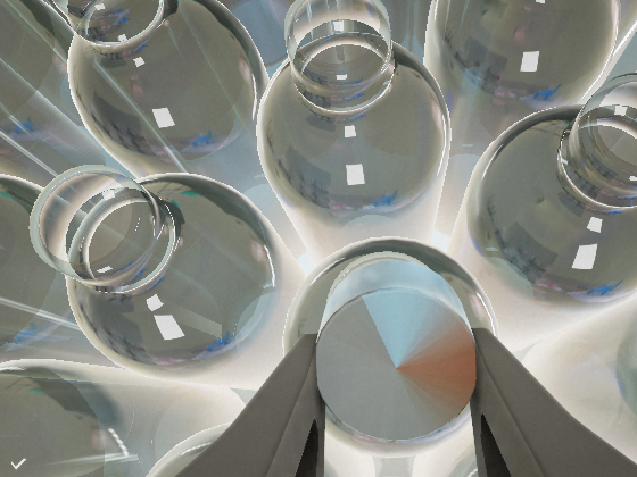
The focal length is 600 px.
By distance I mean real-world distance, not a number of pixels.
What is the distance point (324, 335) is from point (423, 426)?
0.023 meters

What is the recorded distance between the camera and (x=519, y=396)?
78mm

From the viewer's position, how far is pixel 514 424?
73 millimetres

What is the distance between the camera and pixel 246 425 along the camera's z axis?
0.253 ft

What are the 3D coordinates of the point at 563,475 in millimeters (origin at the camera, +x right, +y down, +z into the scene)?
(25, 25, 61)

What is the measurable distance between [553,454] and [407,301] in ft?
0.122

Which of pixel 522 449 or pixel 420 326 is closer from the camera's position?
pixel 522 449

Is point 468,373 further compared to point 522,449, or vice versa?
point 468,373

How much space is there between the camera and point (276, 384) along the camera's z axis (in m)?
0.088

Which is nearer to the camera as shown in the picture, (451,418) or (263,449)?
(263,449)

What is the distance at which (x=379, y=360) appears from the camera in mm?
101

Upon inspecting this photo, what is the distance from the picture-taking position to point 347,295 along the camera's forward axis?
103mm

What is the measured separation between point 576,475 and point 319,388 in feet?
0.164

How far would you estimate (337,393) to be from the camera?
103 mm

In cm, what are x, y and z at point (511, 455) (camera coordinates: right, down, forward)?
(2.5, 2.8, 7.6)

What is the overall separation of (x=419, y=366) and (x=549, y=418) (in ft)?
0.099

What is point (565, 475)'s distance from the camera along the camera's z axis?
0.061 metres

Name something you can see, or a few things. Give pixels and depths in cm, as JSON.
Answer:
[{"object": "transparent bottle", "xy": [568, 174], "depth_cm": 13.8}]
